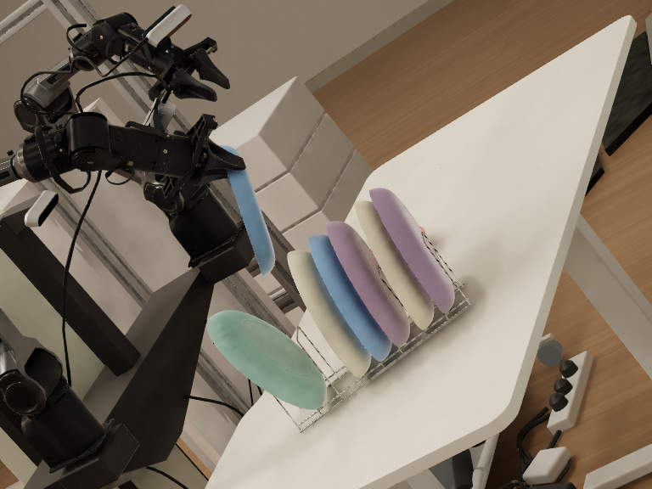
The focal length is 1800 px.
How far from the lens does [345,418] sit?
2.43 meters

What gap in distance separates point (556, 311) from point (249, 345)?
200.8 centimetres

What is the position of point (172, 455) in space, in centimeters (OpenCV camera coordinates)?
(-26.0, 35.8, 305.5)

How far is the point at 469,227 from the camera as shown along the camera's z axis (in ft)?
8.97

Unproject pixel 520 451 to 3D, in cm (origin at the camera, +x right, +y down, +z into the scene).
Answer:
(41.2, 43.8, 381.6)

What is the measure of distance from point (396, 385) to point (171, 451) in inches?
26.69

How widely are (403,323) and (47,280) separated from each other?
0.68m

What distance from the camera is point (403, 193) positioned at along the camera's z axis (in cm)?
312.0

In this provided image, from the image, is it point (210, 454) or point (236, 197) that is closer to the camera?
point (236, 197)

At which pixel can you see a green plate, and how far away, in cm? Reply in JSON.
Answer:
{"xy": [300, 382], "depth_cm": 244.8}

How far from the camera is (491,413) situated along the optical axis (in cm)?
212.3

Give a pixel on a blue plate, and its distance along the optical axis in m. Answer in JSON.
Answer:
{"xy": [250, 211], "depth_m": 2.488}

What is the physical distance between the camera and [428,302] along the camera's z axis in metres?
2.44

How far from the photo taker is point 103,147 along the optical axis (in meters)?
2.38

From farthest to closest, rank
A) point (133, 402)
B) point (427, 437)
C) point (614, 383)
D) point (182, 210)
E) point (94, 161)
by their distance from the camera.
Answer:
1. point (614, 383)
2. point (182, 210)
3. point (133, 402)
4. point (94, 161)
5. point (427, 437)

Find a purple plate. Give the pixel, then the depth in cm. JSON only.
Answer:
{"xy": [381, 310], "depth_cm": 239.6}

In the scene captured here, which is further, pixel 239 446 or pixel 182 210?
pixel 182 210

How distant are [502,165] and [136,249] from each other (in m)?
1.20

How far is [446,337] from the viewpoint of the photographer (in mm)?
2422

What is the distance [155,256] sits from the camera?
3886 millimetres
